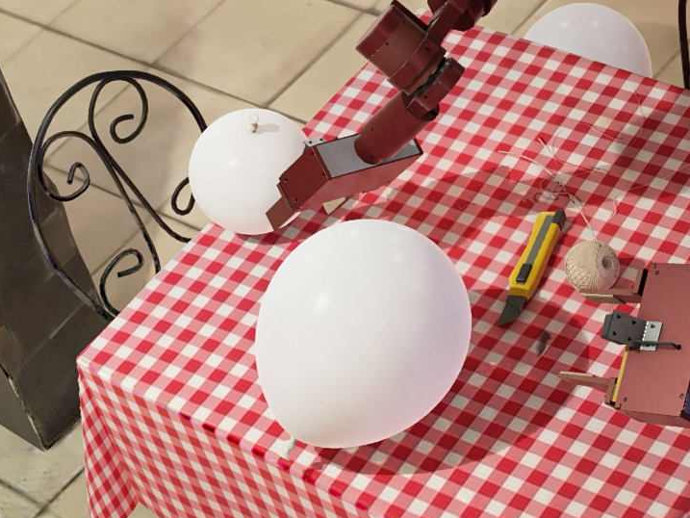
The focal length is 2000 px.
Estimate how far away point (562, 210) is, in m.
2.212
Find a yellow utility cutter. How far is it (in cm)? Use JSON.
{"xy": [529, 279], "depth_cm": 215.5}
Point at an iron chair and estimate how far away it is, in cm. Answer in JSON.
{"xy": [689, 79], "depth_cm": 262.8}
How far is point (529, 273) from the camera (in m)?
2.160
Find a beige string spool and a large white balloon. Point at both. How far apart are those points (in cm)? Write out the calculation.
Beige string spool: pixel (584, 272), depth ≈ 210.4 cm
Large white balloon: pixel (328, 382), depth ≈ 194.8 cm
Difference in the image plane ≈ 29.8 cm
Depth difference = 210.4 - 194.8 = 15.6 cm
Total distance = √(difference in the image plane² + depth difference²) = √(29.8² + 15.6²) = 33.6 cm
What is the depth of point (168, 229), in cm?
268.7
